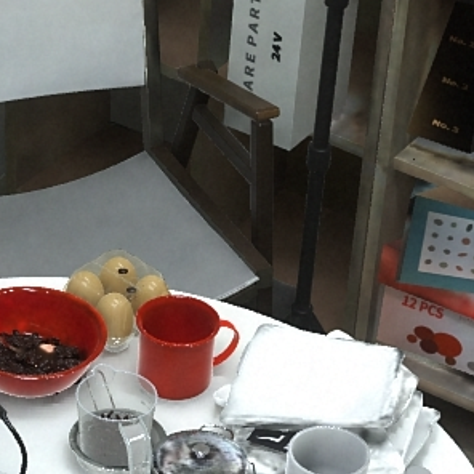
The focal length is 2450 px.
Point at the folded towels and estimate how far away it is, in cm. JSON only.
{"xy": [292, 386], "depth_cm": 254.4}
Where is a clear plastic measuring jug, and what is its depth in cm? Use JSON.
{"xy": [93, 393], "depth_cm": 251.4}
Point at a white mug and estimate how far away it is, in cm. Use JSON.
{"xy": [329, 453], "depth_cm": 246.9}
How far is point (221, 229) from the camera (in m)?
3.396
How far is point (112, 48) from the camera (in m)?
3.551
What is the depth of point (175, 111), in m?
4.128
